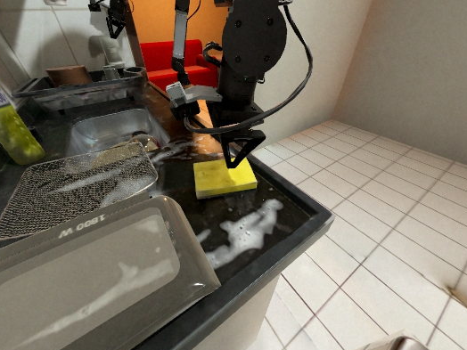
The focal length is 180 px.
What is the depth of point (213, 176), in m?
0.342
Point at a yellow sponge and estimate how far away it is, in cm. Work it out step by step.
Location: (216, 175)
Opposite edges: (195, 181), (252, 173)
Span in pixels = √((252 - 195)² + (181 - 173)²) = 58 px
True span ≈ 11.4 cm
Distance from the camera = focal length × true span / span in pixels = 180 × 11.4 / 58 = 35.4 cm
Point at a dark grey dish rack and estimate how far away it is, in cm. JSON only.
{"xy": [98, 93], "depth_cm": 72.1}
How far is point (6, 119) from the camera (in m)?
0.387
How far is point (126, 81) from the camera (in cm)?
73.7
